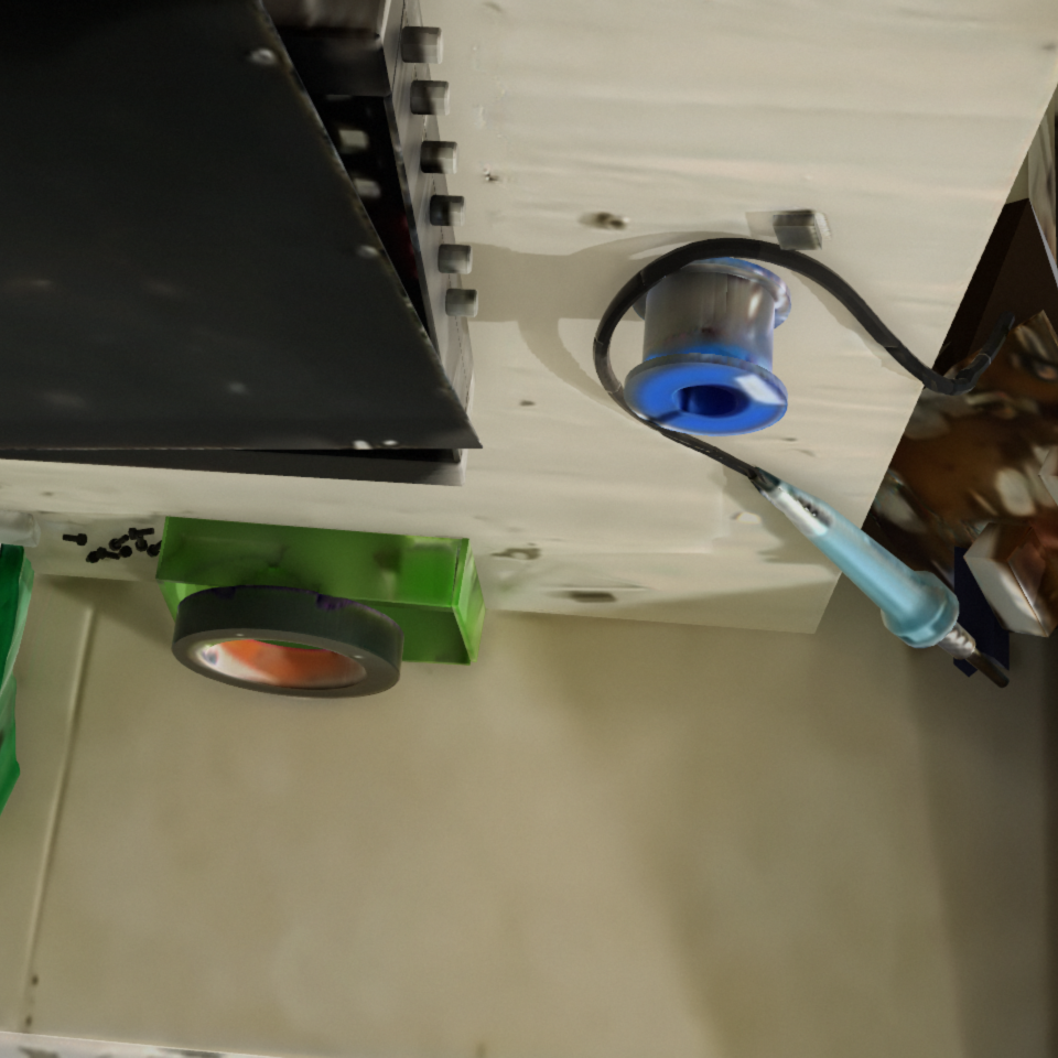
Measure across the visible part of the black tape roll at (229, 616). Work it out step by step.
Real size: about 10.4 cm
Edge pixels: (174, 627), (402, 655)
Size in the image = sqrt((402 - 174)^2 + (655 - 627)^2) = 230 px
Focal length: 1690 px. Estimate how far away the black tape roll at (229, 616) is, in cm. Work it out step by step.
Distance = focal length * real size / size in the image = 1690 * 10.4 / 230 = 76.4 cm
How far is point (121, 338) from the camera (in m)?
0.495
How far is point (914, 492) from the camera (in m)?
0.747
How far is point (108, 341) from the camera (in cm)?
49.8
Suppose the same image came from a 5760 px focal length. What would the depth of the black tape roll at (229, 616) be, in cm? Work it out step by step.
Distance = focal length * real size / size in the image = 5760 * 10.4 / 230 = 260.5 cm
